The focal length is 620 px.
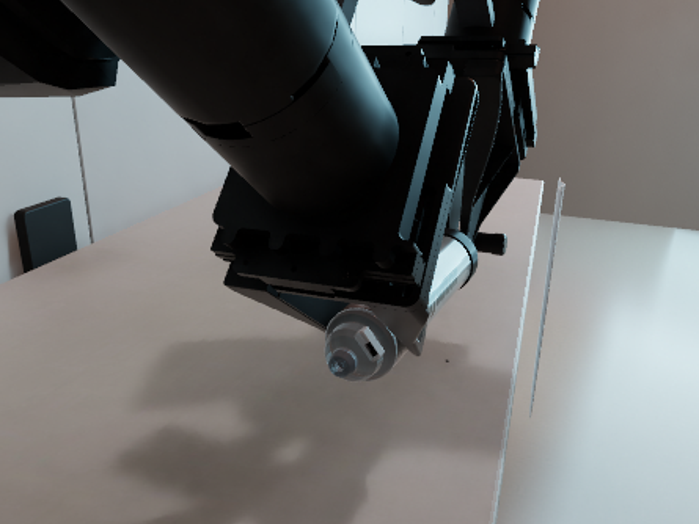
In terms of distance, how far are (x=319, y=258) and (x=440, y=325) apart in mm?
235

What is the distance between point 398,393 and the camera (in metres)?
0.353

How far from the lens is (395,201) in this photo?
0.205m

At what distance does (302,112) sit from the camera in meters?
0.169

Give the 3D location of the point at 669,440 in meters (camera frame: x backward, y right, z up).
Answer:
(-1.518, 0.819, -0.456)

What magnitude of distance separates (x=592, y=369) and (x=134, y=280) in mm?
1651

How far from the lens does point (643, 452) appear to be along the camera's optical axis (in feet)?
4.836

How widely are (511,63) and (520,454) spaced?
1314 mm

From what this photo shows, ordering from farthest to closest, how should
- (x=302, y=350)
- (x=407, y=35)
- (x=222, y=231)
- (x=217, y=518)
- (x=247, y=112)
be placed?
(x=407, y=35), (x=302, y=350), (x=217, y=518), (x=222, y=231), (x=247, y=112)

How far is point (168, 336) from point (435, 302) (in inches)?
7.69

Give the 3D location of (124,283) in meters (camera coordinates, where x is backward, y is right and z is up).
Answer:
(-0.496, -0.173, -0.016)

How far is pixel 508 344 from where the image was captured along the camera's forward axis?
407 mm

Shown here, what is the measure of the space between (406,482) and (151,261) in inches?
13.24

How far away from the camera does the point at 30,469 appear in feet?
0.970

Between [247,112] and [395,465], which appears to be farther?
[395,465]

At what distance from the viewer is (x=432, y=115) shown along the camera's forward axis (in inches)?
8.56

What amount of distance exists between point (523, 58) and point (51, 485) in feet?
1.030

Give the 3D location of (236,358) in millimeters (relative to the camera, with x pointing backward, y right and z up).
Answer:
(-389, -69, -59)

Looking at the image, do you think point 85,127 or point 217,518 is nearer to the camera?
point 217,518

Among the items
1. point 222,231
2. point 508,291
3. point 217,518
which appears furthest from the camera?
point 508,291

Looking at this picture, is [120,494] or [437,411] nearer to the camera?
[120,494]

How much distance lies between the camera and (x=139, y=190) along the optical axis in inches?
26.22

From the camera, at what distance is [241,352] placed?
0.396 meters
